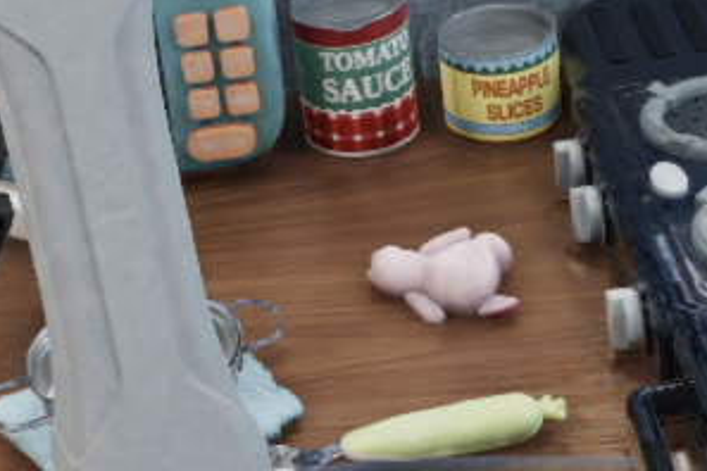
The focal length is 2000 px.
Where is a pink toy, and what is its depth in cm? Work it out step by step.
Pixel: (467, 284)
Endpoints: (371, 285), (506, 270)
Span in the image = √((506 - 371)² + (285 - 270)²) = 136 px
True span ≈ 6.8 cm
Depth = focal length · true span / span in the image = 2000 · 6.8 / 136 = 100.0 cm
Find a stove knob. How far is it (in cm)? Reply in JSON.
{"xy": [572, 155], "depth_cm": 102.9}
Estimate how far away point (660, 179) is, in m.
0.96
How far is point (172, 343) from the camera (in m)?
0.63
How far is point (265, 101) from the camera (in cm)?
109.0
